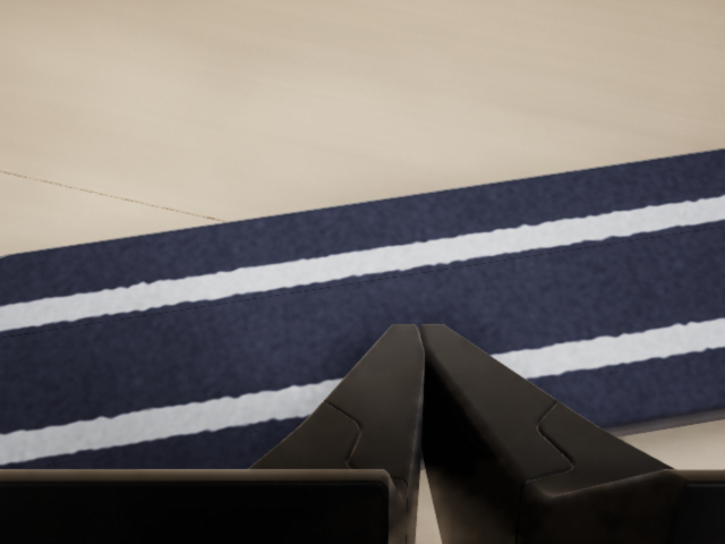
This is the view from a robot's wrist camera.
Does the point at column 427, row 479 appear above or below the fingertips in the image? In the image, the point at column 427, row 479 is below the fingertips.
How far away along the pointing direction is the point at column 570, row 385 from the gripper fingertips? Looks like 0.5cm.
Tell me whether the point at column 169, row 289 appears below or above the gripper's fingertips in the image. In the image, the point at column 169, row 289 is above the gripper's fingertips.
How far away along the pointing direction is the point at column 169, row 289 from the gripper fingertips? Looks like 1.8cm.
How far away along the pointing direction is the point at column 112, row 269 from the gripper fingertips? Looks like 2.1cm.
